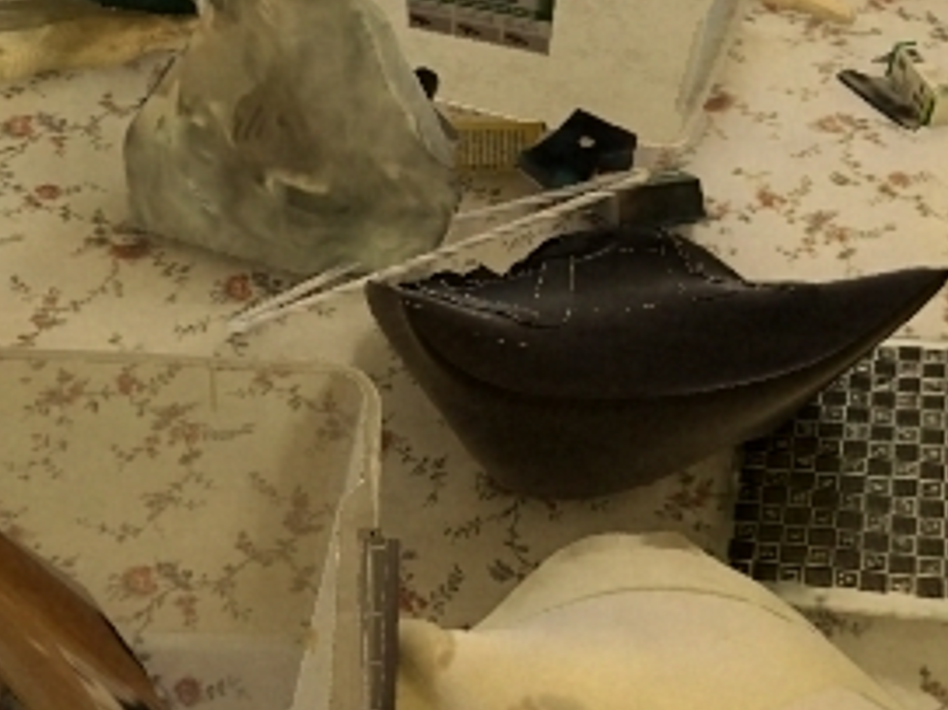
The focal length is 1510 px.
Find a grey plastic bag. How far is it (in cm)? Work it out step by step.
Position in the image: (299, 124)
Opposite edges: (171, 54), (454, 148)
Span in pixels = sqrt((454 - 171)^2 + (148 - 54)^2) = 298 px
Real span: about 27.2 cm
Depth = focal length * real span / span in pixels = 1510 * 27.2 / 298 = 137.8 cm
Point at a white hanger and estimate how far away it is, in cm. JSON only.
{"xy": [638, 176], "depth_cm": 139.0}
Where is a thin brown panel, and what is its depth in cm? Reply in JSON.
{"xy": [85, 648], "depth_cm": 101.8}
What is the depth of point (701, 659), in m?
0.914
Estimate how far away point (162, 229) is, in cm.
149.2
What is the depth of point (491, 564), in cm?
121.4
